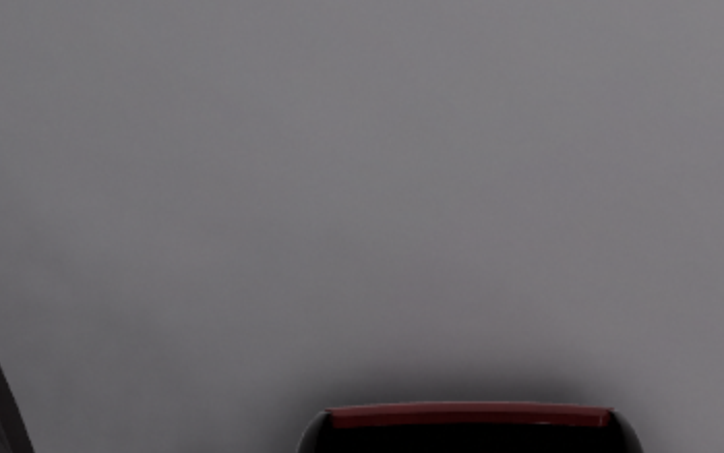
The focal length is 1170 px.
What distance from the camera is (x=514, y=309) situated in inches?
7.57

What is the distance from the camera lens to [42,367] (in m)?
0.201

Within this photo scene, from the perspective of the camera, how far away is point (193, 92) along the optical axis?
7.44 inches

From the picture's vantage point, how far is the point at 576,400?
0.639ft

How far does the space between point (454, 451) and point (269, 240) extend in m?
0.046

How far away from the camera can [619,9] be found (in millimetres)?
181

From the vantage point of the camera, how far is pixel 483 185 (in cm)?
18.8

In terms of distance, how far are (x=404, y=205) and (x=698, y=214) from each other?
48 millimetres

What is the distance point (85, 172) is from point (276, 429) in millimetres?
53

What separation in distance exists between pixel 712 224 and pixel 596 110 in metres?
0.027

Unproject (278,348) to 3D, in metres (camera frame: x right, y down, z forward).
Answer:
(-0.014, 0.020, 0.197)

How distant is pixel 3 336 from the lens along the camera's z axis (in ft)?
0.657

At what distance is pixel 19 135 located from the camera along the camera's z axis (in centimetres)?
19.3

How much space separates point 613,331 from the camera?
19.2 cm

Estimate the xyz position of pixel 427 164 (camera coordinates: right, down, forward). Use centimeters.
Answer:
(1.1, -1.0, 18.8)

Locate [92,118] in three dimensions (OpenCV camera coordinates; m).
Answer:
(-0.043, -0.017, 0.191)

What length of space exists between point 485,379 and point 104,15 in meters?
0.085
